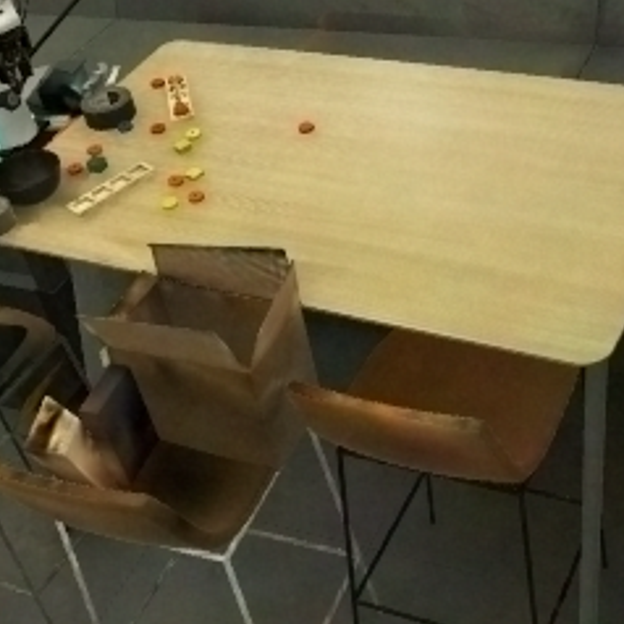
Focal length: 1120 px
Q: What's the spatial distance between the black bowl seen at (43,166) and the cardboard box seen at (213,397)? Answer in a sentence.
A: The direct distance between the black bowl seen at (43,166) and the cardboard box seen at (213,397) works out to 0.9 m.
Q: What's the spatial distance between pixel (575,363) and pixel (494,213)? Answer in a sentence.
A: The direct distance between pixel (575,363) and pixel (494,213) works out to 0.5 m.
Q: What's the spatial distance between the stool seen at (457,428) and pixel (232,391)? Answer in a sentence.
A: The direct distance between the stool seen at (457,428) and pixel (232,391) works out to 0.5 m.
Q: What's the spatial distance between pixel (158,475) and pixel (318,169)? Answer in a sentence.
A: The direct distance between pixel (158,475) and pixel (318,169) works out to 0.8 m.
Q: What's the spatial distance between pixel (486,391) and pixel (557,250)? Answer in a sentence.
A: The direct distance between pixel (486,391) and pixel (557,250) works out to 0.3 m.
